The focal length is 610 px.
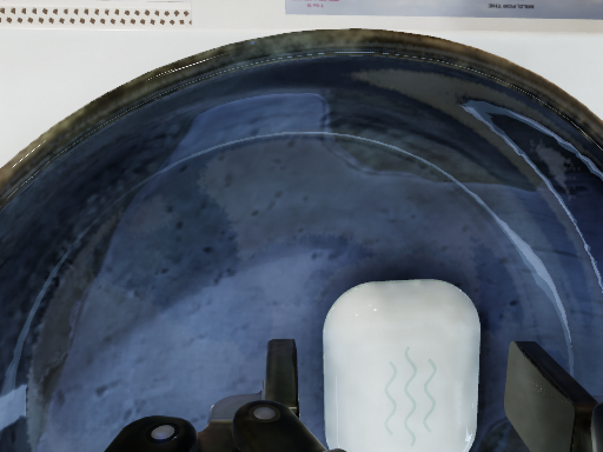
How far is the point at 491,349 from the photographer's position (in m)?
0.188

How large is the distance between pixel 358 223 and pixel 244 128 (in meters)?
0.046

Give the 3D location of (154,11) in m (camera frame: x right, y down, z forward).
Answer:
(-0.077, -0.113, 0.319)

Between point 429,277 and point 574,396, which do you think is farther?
point 429,277

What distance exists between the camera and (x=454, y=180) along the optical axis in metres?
0.167

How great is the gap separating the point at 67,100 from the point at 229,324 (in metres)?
0.076

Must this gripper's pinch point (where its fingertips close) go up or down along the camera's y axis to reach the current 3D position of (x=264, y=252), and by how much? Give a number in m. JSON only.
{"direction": "up", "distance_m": 0.031}

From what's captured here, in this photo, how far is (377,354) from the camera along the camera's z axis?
0.165m

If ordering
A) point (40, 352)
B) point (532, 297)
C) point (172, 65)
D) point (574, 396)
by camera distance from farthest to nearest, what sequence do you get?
point (532, 297), point (40, 352), point (574, 396), point (172, 65)

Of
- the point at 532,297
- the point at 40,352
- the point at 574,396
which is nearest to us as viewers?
the point at 574,396

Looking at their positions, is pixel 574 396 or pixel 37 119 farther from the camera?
pixel 37 119

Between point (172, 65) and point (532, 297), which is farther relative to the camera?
point (532, 297)

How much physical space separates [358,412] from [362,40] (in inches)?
4.08

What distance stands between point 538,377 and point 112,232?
0.109 m

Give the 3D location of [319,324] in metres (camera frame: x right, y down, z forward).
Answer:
(0.005, 0.029, 0.180)

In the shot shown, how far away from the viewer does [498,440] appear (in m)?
0.192

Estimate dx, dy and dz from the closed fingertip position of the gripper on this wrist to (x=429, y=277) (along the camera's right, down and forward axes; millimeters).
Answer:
(12, -23, 15)

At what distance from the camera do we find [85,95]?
165mm

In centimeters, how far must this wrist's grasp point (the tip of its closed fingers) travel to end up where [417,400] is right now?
1.2

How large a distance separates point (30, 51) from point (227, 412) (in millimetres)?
107

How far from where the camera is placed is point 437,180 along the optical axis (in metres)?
0.169

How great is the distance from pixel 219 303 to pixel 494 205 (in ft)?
0.267

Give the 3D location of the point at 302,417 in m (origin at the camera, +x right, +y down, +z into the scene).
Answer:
(0.000, 0.058, 0.185)

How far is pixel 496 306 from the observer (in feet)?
0.605

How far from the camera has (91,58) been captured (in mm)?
163

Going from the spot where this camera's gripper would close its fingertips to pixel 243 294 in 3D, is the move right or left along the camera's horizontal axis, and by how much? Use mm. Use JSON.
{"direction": "left", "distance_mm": 43}

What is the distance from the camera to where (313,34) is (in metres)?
0.111
